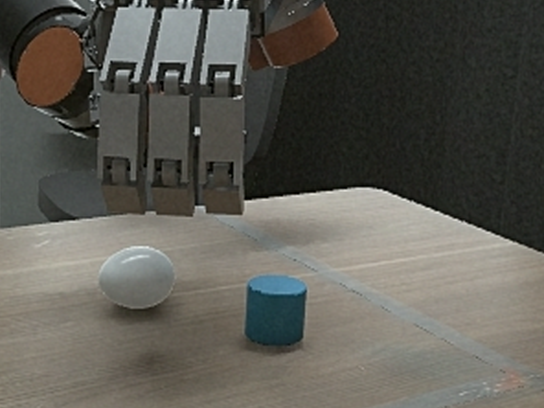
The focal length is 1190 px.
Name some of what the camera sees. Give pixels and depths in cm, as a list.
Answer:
- blue cylinder [267,294]: 83.4 cm

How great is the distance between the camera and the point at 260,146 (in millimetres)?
2752

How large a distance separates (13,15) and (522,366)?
67.2 cm

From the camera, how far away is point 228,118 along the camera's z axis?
29.73 inches

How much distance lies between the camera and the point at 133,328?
0.86 metres

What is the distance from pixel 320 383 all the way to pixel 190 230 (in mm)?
344

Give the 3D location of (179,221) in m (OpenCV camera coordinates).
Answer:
(-0.089, 0.017, 1.128)

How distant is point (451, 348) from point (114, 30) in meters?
0.33

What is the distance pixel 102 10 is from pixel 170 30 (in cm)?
12.6

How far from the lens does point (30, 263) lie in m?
0.98

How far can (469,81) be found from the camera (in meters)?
2.75

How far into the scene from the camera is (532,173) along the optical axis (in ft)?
8.74

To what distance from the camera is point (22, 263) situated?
3.223 ft

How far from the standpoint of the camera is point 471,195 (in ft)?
9.16

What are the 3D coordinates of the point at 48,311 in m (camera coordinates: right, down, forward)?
(-0.167, 0.080, 0.882)

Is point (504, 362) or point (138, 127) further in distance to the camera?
point (504, 362)
